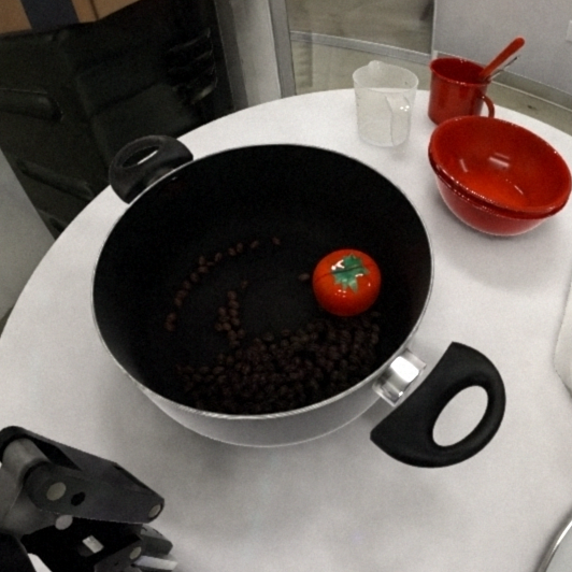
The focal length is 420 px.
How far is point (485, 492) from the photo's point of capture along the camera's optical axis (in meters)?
0.265

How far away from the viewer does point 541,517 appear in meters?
0.245

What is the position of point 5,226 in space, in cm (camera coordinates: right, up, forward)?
(-89.4, 19.3, 110.9)

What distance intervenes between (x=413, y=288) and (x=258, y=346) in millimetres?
137

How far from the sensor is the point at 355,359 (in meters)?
0.327

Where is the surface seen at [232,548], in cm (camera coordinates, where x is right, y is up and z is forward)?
(-3.6, -19.2, 25.9)

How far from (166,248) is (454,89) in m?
0.409

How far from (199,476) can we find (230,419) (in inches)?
4.52

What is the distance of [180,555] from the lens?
257 millimetres

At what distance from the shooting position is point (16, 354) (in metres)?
0.370

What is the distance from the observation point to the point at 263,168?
374 millimetres

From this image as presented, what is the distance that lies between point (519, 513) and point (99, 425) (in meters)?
0.354

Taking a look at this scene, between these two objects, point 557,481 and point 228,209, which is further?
point 228,209

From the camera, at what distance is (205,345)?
360 mm

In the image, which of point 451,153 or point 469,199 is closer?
point 469,199

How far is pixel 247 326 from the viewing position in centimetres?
36.9

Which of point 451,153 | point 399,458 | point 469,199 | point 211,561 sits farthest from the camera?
point 451,153

